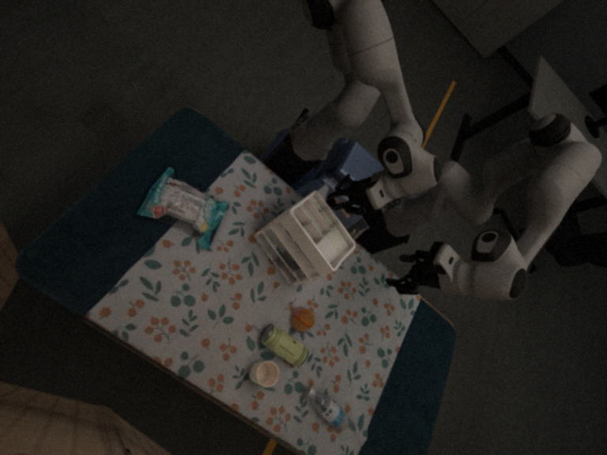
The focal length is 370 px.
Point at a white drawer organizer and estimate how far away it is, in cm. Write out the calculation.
Location: (333, 244)
Opposite edges: (292, 205), (337, 267)
Apparent size = sqrt((337 - 292)^2 + (267 - 205)^2) = 77 px
True size: about 21.9 cm
Depth = focal length * true size / apparent size = 370 * 21.9 / 77 = 105.2 cm
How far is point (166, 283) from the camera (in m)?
1.05
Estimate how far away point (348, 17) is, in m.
0.82
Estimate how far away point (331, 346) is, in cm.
126.1
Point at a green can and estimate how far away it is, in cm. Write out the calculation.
Location: (296, 351)
Opposite edges: (263, 331), (305, 359)
Apparent size = sqrt((305 - 263)^2 + (359 - 331)^2) = 50 px
True size: about 15.4 cm
Depth = focal length * true size / apparent size = 370 * 15.4 / 50 = 114.0 cm
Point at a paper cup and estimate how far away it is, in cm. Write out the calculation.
Location: (268, 376)
Opposite edges: (249, 374), (278, 374)
Apparent size = 278 - 249 = 29 px
True size: about 8.8 cm
Depth = focal length * true size / apparent size = 370 * 8.8 / 29 = 112.3 cm
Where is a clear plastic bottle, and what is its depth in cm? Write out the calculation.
Location: (332, 408)
Opposite edges: (314, 397), (347, 426)
Apparent size = sqrt((347 - 314)^2 + (426 - 397)^2) = 44 px
True size: about 14.1 cm
Depth = focal length * true size / apparent size = 370 * 14.1 / 44 = 118.6 cm
